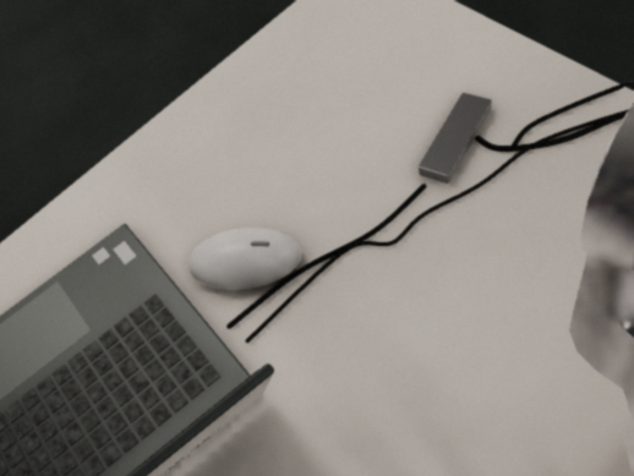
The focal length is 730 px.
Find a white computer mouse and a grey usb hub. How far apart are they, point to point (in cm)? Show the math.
White computer mouse: pixel (219, 263), depth: about 66.1 cm
Grey usb hub: pixel (446, 149), depth: about 68.5 cm
Gap in the image plane: about 23.6 cm
Depth gap = 68.5 - 66.1 = 2.4 cm
Total distance = sqrt(gap in the image plane^2 + depth gap^2) = sqrt(23.6^2 + 2.4^2) = 23.7 cm
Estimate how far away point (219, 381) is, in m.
0.616
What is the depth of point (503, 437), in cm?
54.7
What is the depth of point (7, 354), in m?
0.687
